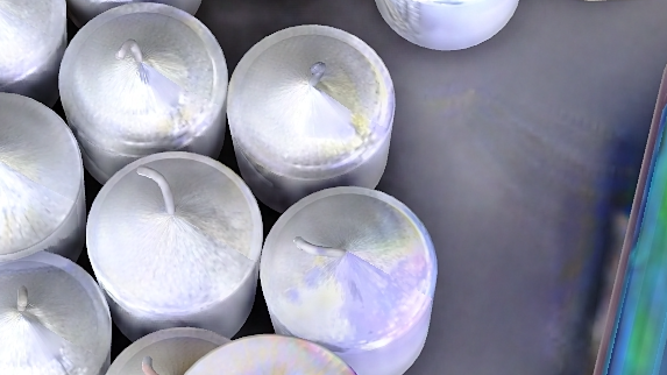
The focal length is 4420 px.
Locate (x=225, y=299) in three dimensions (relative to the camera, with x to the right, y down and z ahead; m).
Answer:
(-0.024, 0.025, 0.969)

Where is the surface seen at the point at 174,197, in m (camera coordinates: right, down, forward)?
(-0.035, 0.002, 0.969)

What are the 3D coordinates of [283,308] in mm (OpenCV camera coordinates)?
(-11, 26, 966)

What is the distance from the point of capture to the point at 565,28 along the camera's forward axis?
1.031 metres

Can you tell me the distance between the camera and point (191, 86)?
98.9cm

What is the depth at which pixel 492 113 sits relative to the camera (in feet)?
3.357

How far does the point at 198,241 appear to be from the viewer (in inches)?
38.04

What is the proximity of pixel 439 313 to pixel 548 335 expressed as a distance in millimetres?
25

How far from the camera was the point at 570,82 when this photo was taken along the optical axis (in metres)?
1.026

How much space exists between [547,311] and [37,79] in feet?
0.416

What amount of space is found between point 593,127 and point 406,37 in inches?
1.89

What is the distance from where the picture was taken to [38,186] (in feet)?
3.199

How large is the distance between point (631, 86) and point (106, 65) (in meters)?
0.125

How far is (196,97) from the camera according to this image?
0.989 m

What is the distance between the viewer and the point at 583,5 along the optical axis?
3.389 ft

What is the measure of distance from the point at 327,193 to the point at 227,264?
0.028 metres

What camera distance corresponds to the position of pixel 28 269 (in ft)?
3.199

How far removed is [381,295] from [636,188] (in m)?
0.083
